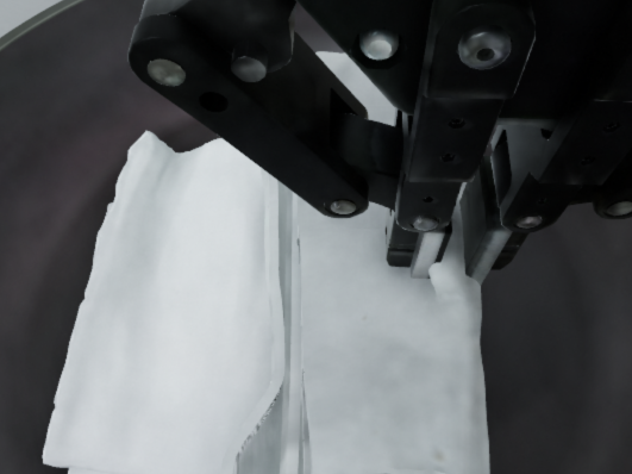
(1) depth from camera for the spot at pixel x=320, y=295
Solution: about 15.3 cm
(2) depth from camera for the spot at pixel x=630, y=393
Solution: about 19.5 cm
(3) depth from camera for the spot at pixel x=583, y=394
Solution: about 20.2 cm
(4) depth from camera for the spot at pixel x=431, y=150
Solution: about 9.4 cm
